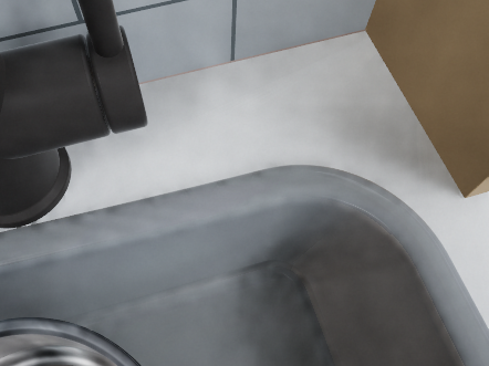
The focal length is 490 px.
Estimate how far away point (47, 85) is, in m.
0.120
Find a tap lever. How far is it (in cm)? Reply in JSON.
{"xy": [94, 0], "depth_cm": 10.6}
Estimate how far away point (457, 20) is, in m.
0.139
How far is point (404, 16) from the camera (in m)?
0.164
